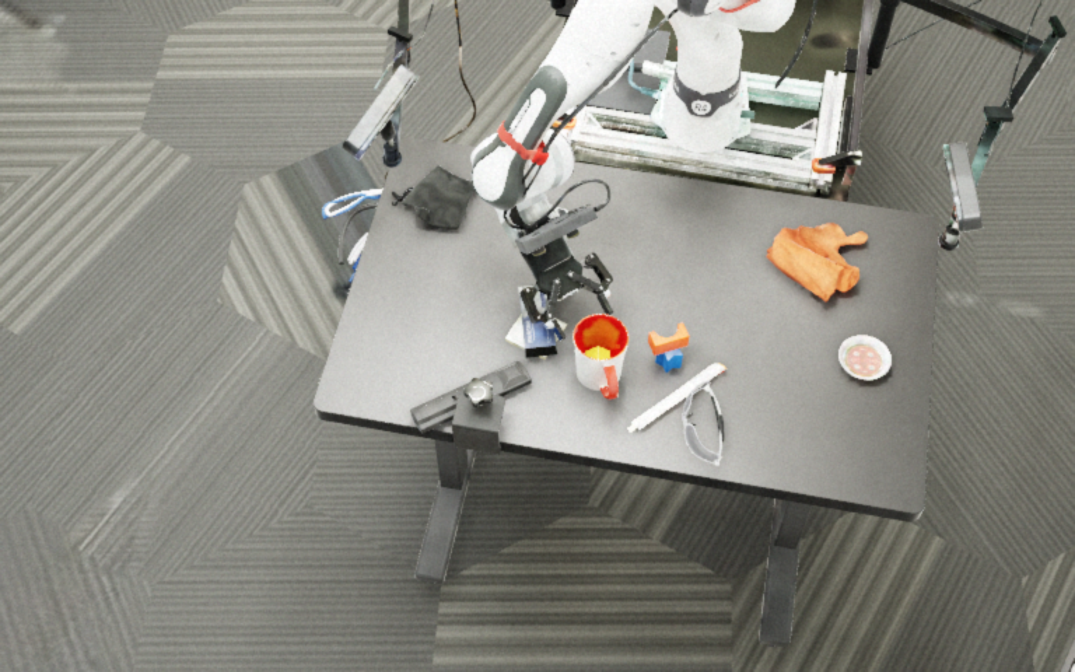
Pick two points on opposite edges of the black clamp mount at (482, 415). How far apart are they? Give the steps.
Actual span ≈ 7.6 cm
Edges: (455, 413), (502, 417)
Apparent span = √((502 − 455)² + (417 − 413)²) = 47 px
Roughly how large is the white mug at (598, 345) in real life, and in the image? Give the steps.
Actual span ≈ 12.9 cm
Edges: (591, 388), (605, 313)
Apparent span = √((605 − 591)² + (388 − 313)²) = 76 px
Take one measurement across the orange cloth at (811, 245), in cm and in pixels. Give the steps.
Actual span ≈ 15.6 cm
Edges: (785, 228), (859, 276)
Apparent span = √((859 − 785)² + (276 − 228)²) = 88 px
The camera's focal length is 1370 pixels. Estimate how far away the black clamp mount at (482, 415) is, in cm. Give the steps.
Depth = focal length × actual span ÷ apparent span = 1370 × 7.6 ÷ 47 = 221.5 cm
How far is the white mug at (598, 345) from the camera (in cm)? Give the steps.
Depth = focal length × actual span ÷ apparent span = 1370 × 12.9 ÷ 76 = 232.5 cm
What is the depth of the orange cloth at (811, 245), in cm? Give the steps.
Depth = focal length × actual span ÷ apparent span = 1370 × 15.6 ÷ 88 = 242.9 cm
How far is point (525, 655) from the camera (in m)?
2.893
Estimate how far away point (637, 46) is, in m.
1.972
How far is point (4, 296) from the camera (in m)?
3.418
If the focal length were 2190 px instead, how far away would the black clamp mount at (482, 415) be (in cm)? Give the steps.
Depth = focal length × actual span ÷ apparent span = 2190 × 7.6 ÷ 47 = 354.1 cm
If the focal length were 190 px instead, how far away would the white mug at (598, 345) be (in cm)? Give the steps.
Depth = focal length × actual span ÷ apparent span = 190 × 12.9 ÷ 76 = 32.2 cm
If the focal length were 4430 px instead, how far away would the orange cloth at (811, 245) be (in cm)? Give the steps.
Depth = focal length × actual span ÷ apparent span = 4430 × 15.6 ÷ 88 = 785.3 cm
